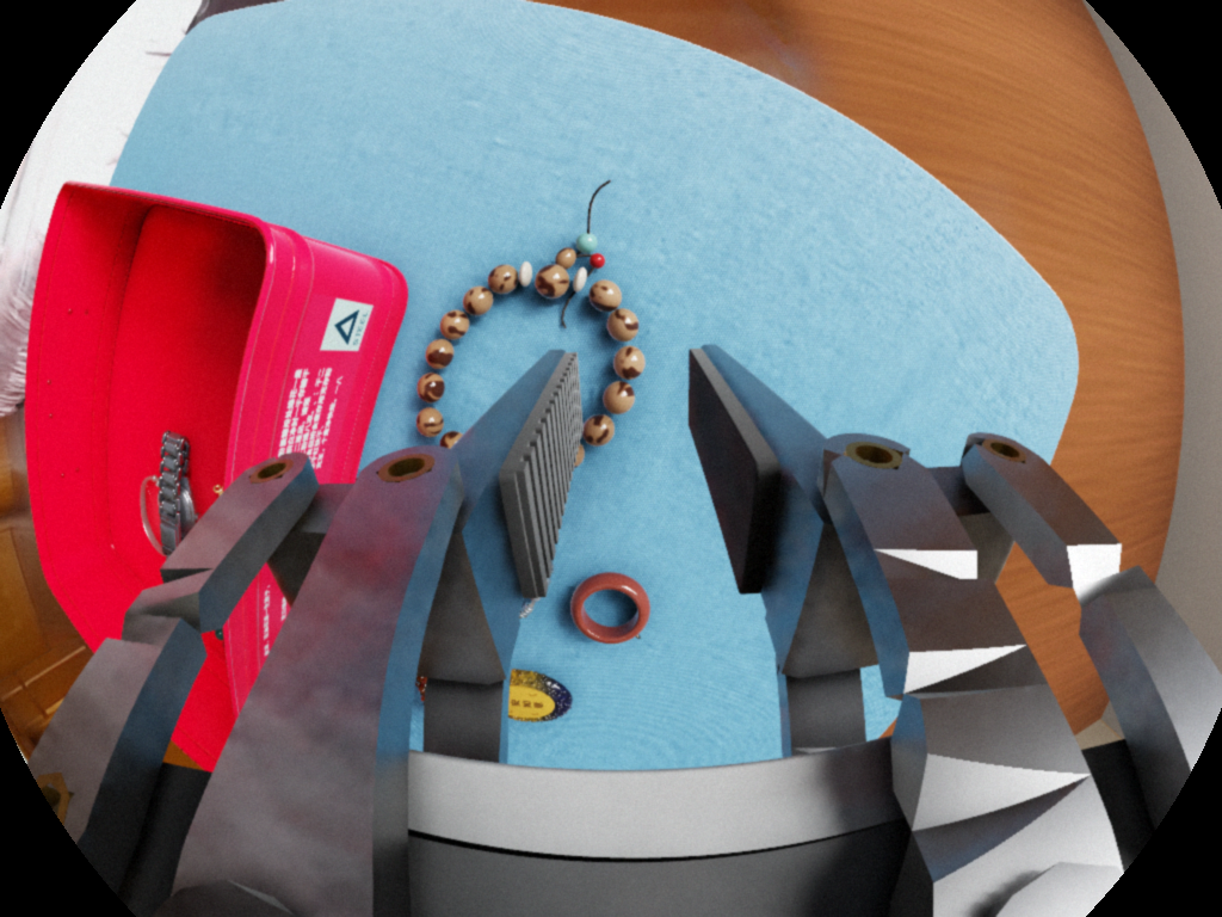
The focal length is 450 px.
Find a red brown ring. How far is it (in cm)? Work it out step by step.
Location: (610, 638)
Edges: (570, 607), (650, 607)
Size in the image = 650 - 570 = 80 px
True size ≈ 2.8 cm
Distance = focal length * true size / size in the image = 450 * 2.8 / 80 = 15.8 cm
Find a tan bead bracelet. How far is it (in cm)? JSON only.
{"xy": [553, 282], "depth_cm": 13.1}
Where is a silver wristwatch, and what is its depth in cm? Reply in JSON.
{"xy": [174, 502], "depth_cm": 15.7}
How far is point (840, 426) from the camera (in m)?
0.14
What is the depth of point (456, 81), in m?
0.13
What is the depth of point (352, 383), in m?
0.14
